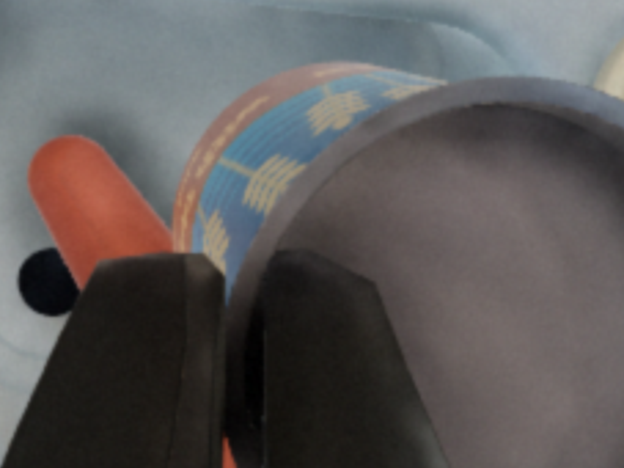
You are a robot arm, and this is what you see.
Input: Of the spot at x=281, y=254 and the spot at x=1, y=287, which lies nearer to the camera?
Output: The spot at x=281, y=254.
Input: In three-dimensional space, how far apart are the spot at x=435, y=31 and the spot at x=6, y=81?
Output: 10.9 cm.
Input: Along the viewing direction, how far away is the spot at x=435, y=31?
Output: 29.5 cm.
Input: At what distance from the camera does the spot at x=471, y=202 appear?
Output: 14.1 cm.
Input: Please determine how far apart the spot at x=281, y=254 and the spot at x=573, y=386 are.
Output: 4.6 cm.
